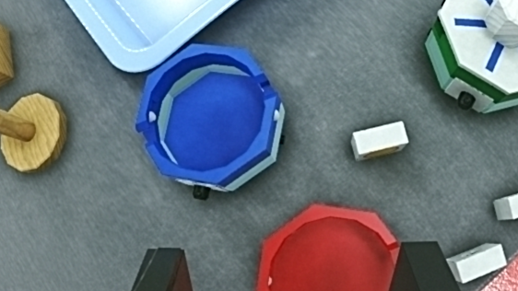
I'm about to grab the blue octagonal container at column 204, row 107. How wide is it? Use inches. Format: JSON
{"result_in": 3.0}
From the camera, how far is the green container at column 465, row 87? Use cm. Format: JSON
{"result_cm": 23.6}
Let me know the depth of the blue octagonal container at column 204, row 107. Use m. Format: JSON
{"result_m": 0.273}
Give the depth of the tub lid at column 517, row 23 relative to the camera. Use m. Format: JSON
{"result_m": 0.187}
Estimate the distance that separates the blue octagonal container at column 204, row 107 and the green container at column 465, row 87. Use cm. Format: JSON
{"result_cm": 16.0}
